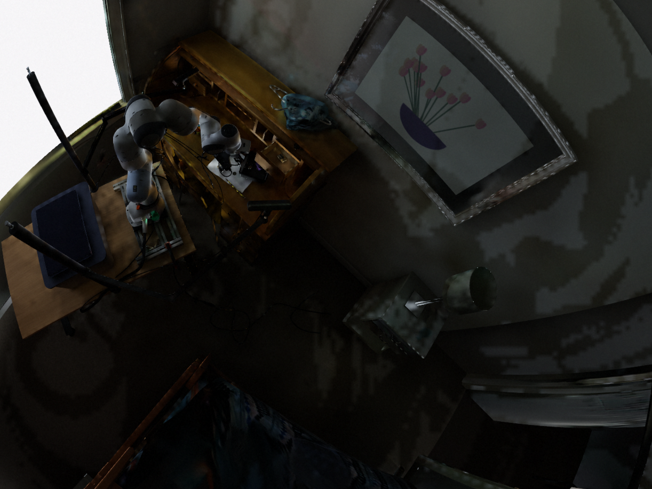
**Question:** Which has more distance from the camera: the wooden drawer at (267,155) or the blue cloth at (297,110)?
**Answer:** The wooden drawer sits farther back.

**Question:** Is the separation between the surface at (411,28) and the camera under 41 cm? Reply YES or NO.
**Answer:** NO

**Question:** From the blue cloth at (297,110), how far is the wooden drawer at (267,155)?
**Answer:** It comes to 36 cm.

